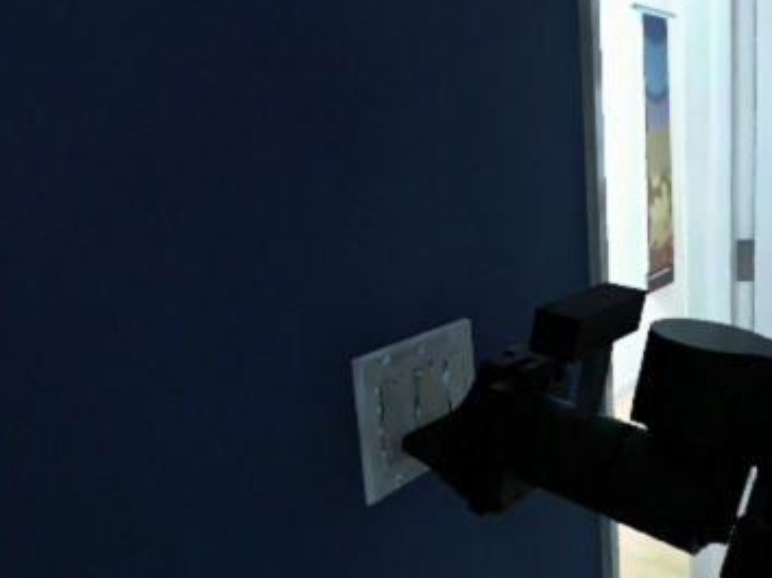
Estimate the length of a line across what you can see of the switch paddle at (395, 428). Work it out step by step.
Physical size: about 6.2 cm
Endpoints: (391, 384), (399, 464)
Size in pixels = sqrt((399 - 391)^2 + (464 - 384)^2) = 80 px
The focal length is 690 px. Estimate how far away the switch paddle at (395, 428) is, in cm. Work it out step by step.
Depth = focal length * physical size / size in pixels = 690 * 6.2 / 80 = 53.5 cm
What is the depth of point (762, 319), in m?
1.419
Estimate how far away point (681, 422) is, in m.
0.352
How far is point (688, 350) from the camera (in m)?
0.341
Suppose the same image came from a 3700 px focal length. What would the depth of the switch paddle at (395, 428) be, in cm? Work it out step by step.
Depth = focal length * physical size / size in pixels = 3700 * 6.2 / 80 = 286.8 cm
